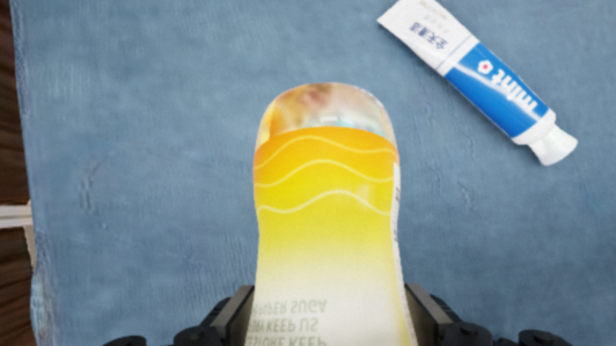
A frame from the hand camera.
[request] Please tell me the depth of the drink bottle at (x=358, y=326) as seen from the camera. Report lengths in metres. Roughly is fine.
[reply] 0.10 m
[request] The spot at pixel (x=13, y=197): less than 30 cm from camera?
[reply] no
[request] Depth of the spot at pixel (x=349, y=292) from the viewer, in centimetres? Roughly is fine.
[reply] 11 cm
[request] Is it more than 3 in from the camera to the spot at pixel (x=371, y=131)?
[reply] yes
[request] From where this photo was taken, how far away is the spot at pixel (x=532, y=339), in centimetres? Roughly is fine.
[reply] 9 cm
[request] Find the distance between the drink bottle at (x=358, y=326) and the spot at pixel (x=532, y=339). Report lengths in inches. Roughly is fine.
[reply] 2 in
